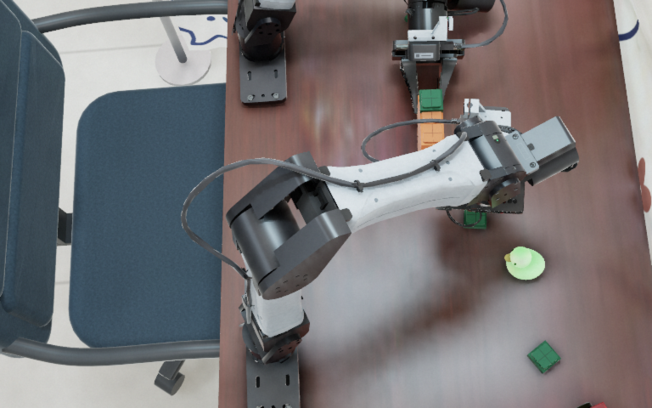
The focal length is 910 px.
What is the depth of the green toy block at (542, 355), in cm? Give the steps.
Actual span ~ 3.1 cm
Endpoints: (536, 347), (551, 366)
Span in pixels = sqrt((551 - 536)**2 + (366 - 347)**2) = 24 px
Distance = focal length * actual span / span in pixels = 910 * 3.1 / 24 = 117.5 cm
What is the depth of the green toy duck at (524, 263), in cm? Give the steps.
Actual span ~ 5.2 cm
Endpoints: (511, 250), (537, 276)
Span in pixels = sqrt((537 - 511)**2 + (276 - 250)**2) = 37 px
Distance = focal length * actual span / span in pixels = 910 * 5.2 / 37 = 127.9 cm
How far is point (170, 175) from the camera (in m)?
1.64
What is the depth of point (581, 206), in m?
1.29
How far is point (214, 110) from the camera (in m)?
1.68
